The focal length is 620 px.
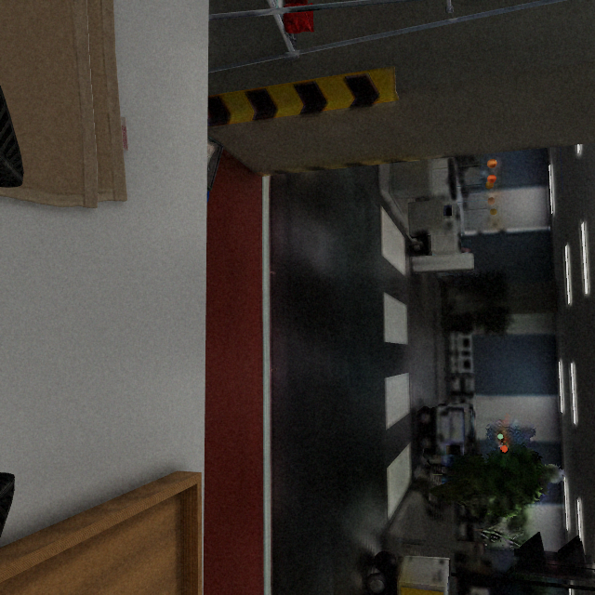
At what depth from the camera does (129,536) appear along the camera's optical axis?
48.0cm

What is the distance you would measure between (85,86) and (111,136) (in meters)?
0.04

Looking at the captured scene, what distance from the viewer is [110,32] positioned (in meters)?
0.48

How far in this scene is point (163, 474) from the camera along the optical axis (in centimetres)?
54.5

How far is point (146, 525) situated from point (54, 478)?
118 mm

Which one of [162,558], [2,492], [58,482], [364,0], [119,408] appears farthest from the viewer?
[364,0]

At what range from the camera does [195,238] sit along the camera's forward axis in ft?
2.03

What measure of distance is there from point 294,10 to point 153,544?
1.73m

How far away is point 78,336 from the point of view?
0.44m

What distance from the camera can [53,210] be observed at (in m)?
0.42

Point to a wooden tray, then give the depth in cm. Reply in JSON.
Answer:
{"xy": [25, 557], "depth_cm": 35.2}

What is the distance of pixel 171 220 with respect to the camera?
57.5 centimetres

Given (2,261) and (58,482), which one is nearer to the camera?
(2,261)

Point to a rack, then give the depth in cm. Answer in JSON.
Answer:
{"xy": [278, 9], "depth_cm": 186.5}

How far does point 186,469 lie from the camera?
585 millimetres

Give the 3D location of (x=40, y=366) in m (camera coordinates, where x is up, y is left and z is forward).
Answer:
(-0.045, 0.169, 0.404)

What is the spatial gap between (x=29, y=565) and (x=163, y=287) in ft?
0.86

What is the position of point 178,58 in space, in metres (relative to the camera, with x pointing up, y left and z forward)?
(0.233, 0.115, 0.599)

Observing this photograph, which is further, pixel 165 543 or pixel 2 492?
pixel 165 543
